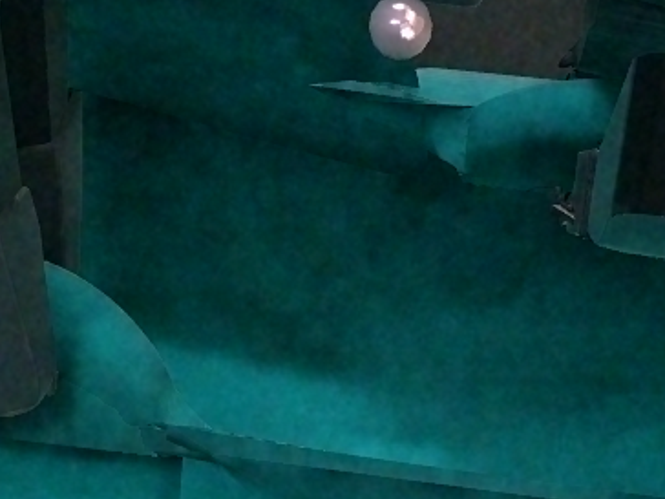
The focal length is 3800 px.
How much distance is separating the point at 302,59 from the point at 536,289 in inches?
1.90

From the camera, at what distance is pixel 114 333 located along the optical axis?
474mm

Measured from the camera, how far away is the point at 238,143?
1.899 ft

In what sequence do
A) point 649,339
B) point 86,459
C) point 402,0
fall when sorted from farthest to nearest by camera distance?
point 649,339 > point 86,459 > point 402,0

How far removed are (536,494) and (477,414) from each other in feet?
0.277

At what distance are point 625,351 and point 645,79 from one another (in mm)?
128

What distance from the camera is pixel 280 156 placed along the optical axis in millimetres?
577

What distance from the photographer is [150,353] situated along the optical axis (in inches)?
18.83

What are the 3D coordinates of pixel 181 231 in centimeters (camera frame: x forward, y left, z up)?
(56.8, 2.3, 0.3)

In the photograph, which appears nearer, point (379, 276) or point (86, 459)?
point (86, 459)

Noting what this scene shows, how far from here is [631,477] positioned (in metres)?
0.534

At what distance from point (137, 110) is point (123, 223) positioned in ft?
0.075

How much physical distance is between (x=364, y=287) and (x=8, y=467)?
87mm

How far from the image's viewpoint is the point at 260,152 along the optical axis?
0.577 metres

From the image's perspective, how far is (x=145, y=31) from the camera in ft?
1.845

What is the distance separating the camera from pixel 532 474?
53.5 centimetres

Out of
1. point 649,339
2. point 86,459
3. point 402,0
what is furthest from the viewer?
point 649,339

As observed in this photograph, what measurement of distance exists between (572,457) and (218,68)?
3.18 inches

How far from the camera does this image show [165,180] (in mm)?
575

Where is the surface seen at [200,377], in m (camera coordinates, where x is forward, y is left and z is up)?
(0.550, 0.019, -0.019)

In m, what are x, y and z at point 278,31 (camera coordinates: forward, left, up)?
(0.547, 0.008, 0.031)

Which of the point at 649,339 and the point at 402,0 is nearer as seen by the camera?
the point at 402,0
